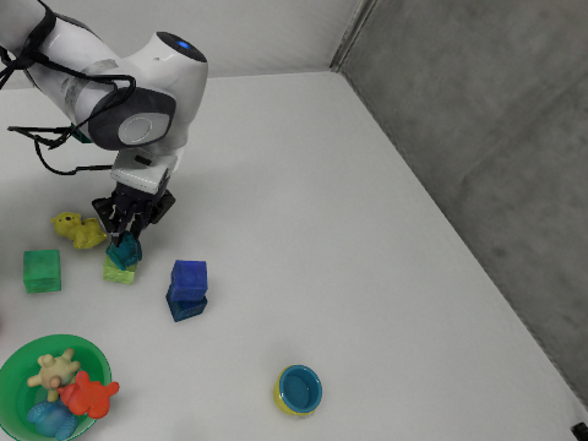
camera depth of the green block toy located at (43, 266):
0.705 m
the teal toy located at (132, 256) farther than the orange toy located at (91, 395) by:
0.160 m
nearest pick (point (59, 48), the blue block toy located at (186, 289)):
point (59, 48)
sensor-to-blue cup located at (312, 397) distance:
0.784 m
